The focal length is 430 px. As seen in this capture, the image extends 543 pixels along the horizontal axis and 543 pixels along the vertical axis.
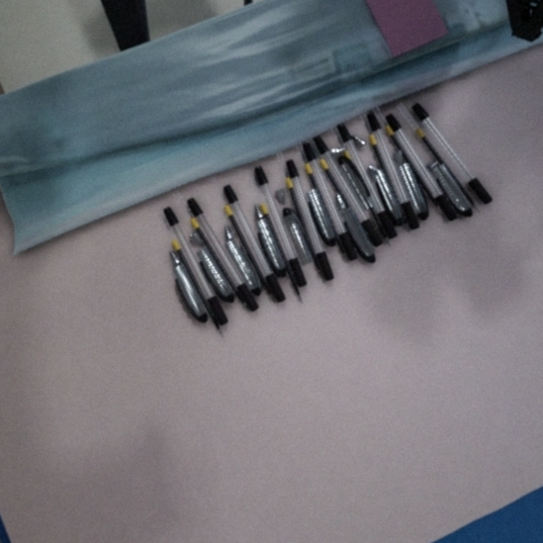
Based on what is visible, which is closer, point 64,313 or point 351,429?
point 64,313

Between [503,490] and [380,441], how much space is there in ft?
0.43

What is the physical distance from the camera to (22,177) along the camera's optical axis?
358mm

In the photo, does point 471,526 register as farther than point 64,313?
Yes

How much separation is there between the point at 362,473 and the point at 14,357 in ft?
1.14

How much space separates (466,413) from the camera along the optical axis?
458 millimetres

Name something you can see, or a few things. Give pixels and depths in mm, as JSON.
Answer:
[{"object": "light blue sheet", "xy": [67, 139], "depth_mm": 354}, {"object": "clear pen barrel", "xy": [459, 161], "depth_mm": 446}, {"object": "pink paper", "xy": [396, 7], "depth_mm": 398}, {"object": "pen cap", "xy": [320, 220], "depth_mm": 422}]

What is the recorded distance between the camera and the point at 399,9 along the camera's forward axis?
0.40 m

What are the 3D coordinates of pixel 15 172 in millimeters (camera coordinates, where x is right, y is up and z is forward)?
(-228, 88, 353)

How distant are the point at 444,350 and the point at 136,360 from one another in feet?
0.99

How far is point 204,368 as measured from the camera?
1.367ft

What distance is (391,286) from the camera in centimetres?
44.6

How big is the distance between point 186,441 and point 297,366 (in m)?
0.13

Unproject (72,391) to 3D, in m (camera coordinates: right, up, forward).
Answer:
(-0.188, -0.111, 0.397)

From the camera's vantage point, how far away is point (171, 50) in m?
0.37

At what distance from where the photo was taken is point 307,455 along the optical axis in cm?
43.3

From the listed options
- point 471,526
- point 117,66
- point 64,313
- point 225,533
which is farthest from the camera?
point 471,526

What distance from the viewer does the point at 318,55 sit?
390 mm
